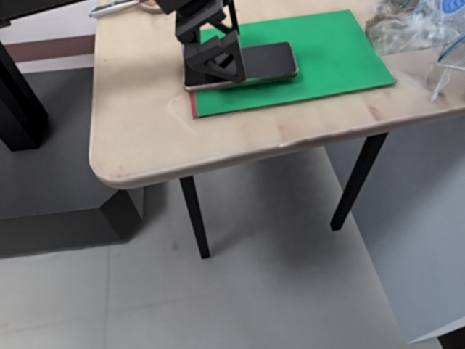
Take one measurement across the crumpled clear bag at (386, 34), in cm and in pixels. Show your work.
Actual span: about 8.2 cm
Edge pixels: (366, 37), (421, 29)
Span in pixels = sqrt((421 - 366)^2 + (37 - 29)^2) = 56 px
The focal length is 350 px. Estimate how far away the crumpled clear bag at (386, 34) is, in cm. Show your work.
Distance from the camera = focal length * actual span / span in pixels = 350 * 8.2 / 56 = 51.2 cm
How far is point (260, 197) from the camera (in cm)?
121.5
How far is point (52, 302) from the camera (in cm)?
100.9
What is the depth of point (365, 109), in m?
0.48
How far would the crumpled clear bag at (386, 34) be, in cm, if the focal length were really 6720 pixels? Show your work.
Distance from the camera = focal length * actual span / span in pixels = 6720 * 8.2 / 56 = 984.0 cm
